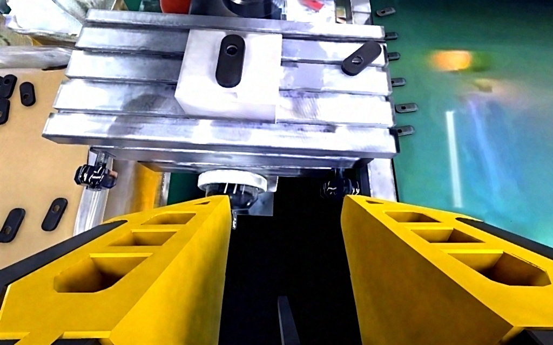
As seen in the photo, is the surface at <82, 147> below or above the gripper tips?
Above

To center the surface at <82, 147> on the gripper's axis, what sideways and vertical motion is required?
Left 32.1 cm, down 8.8 cm

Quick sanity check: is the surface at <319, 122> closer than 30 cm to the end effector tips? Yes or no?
Yes

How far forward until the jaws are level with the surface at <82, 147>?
25.7 cm

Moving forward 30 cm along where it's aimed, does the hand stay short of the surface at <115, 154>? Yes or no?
No

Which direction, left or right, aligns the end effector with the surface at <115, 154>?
Left

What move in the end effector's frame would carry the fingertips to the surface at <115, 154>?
Left 16.7 cm, down 4.0 cm, forward 13.0 cm

